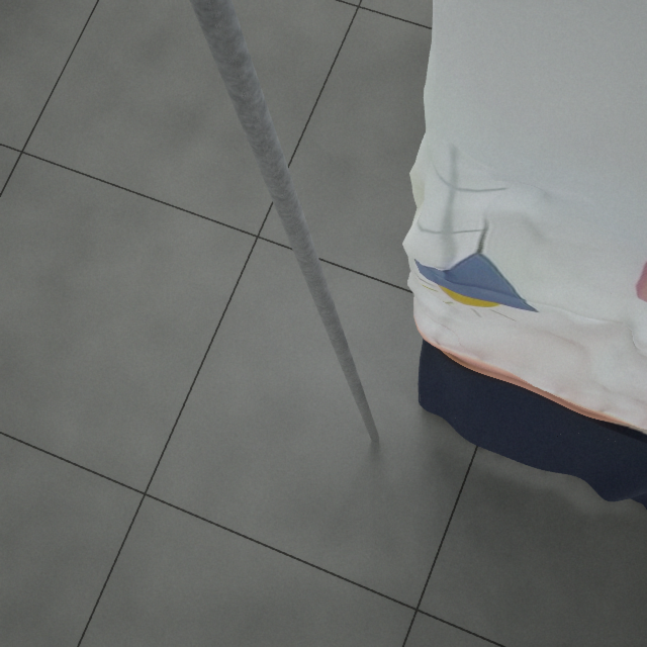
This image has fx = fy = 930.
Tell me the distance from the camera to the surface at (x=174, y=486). About 1.93 metres
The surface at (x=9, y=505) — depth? About 1.96 metres
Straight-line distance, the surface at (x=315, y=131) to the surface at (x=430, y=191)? About 1.38 metres
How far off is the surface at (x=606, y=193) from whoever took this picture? About 0.63 metres
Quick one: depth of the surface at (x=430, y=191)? About 0.76 metres
